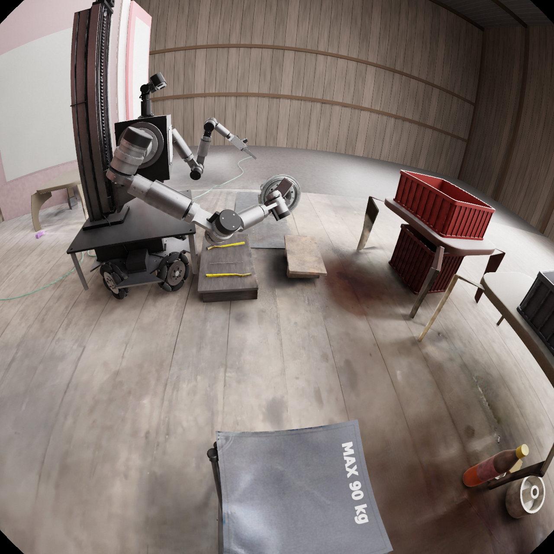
ok so the wooden block stand at pixel 298,248 and the low table at pixel 513,289, which one is further away from the camera in this shot
(1) the low table
(2) the wooden block stand
Answer: (2) the wooden block stand
Of the surface at 268,184 and the surface at 201,409, which one is farther from the camera?
(1) the surface at 201,409
(2) the surface at 268,184
Answer: (2) the surface at 268,184
Give the 3D distance separating the red crate at pixel 423,199 and the wooden block stand at pixel 298,248.
(1) 65.3 cm
(2) 39.7 cm
Answer: (1) 65.3 cm
